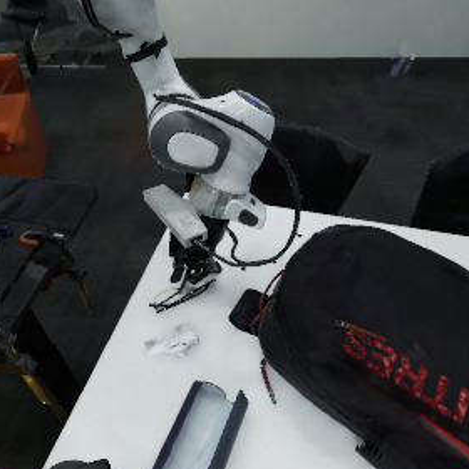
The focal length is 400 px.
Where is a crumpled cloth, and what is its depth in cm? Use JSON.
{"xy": [180, 344], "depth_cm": 67.6}
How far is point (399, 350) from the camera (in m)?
0.52
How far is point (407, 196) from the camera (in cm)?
199.0
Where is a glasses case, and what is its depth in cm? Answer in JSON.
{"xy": [193, 451], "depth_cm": 56.9}
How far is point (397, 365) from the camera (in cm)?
50.2
